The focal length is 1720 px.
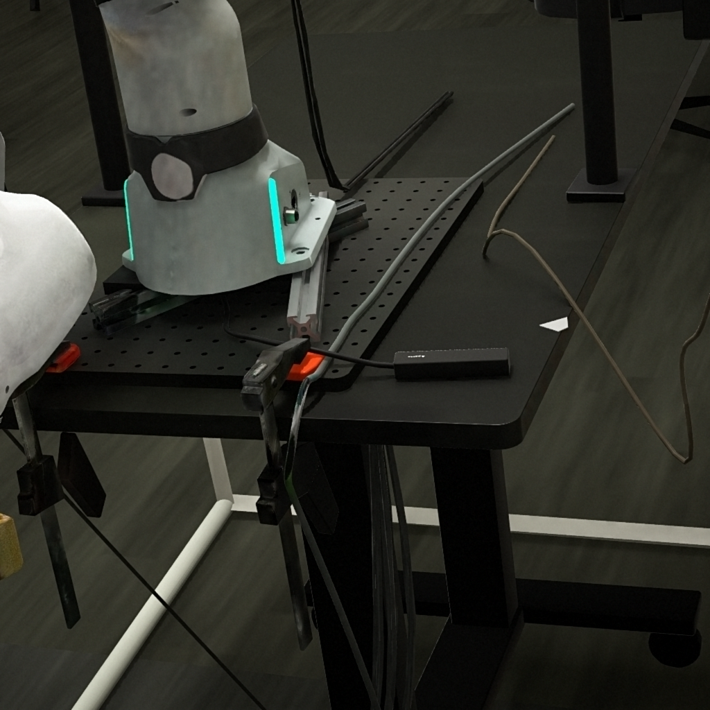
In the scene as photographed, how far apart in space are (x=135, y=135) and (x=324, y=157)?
0.27 meters

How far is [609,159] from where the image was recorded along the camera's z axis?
1.69 meters

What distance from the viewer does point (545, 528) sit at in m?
2.80

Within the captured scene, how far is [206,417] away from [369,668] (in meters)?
0.63

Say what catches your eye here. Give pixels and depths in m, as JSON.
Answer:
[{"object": "black hub", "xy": [403, 368], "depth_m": 1.388}]

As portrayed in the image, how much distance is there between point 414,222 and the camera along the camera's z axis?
1.68 meters

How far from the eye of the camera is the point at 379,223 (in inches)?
66.34

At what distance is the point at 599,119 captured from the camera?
167.5 centimetres

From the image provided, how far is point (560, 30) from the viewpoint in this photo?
2277 millimetres

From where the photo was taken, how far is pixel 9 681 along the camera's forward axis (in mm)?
2635

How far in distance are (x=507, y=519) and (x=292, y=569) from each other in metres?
1.00

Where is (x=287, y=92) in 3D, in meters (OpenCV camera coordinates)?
(-0.086, -0.333, 2.182)

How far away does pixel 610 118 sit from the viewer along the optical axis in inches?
66.03

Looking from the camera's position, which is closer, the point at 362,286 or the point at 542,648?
the point at 362,286

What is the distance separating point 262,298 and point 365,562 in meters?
0.42

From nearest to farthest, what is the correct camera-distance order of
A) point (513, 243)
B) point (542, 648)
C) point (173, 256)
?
1. point (173, 256)
2. point (513, 243)
3. point (542, 648)

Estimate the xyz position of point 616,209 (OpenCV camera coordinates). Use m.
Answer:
(0.255, -0.142, 1.673)

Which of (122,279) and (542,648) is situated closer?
(122,279)
